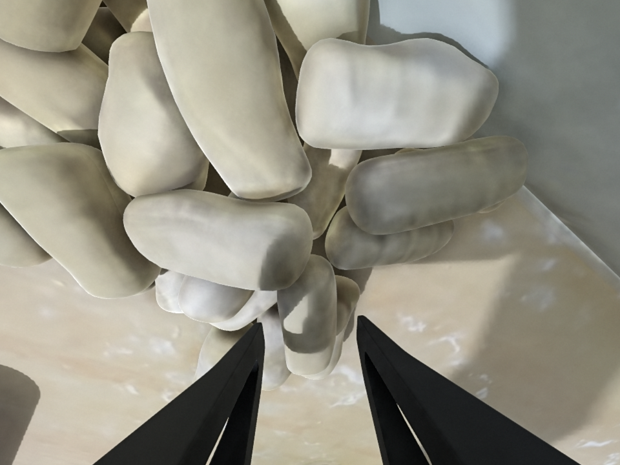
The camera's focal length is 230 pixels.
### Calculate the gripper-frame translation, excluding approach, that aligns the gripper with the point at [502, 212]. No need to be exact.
right 11cm, up 4cm

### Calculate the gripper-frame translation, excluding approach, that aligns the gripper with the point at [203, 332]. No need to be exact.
left 7cm, down 4cm

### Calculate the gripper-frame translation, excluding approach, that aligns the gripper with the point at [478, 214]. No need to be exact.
right 10cm, up 4cm

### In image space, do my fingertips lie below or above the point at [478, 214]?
below

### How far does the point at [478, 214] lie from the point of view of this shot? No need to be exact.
13cm

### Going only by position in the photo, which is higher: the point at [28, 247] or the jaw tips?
the point at [28, 247]

